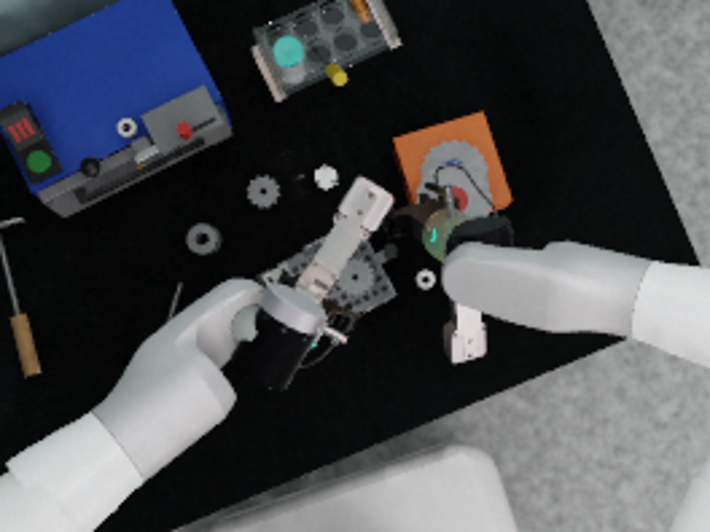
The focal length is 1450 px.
Estimate depth: the orange block located at column 428, row 138.
Answer: 1.73 meters
For my depth test, please say which of the spot at column 563, row 342 and the spot at column 291, row 366 is the farther object.
Answer: the spot at column 563, row 342
From this vantage point, how far off is the spot at column 270, row 76?
Answer: 1.79 meters
Estimate depth: the clear test tube rack located at column 342, row 25.
Answer: 1.73 meters
